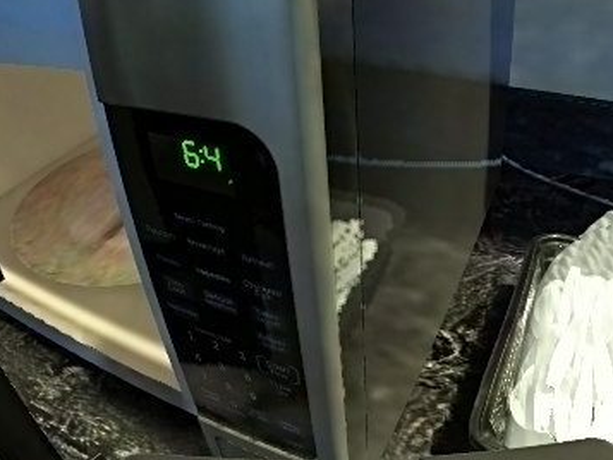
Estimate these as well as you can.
What's the distance to the spot at pixel (121, 133) from the camera position? Tell me briefly. -> The distance from the camera to the spot at pixel (121, 133) is 0.220m.
What's the distance to the spot at pixel (344, 388) from the camera position? Tell me briefly. -> The distance from the camera to the spot at pixel (344, 388) is 0.256m.
What's the distance to the spot at pixel (361, 256) from the camera position? Tell me briefly. -> The distance from the camera to the spot at pixel (361, 256) is 0.237m.
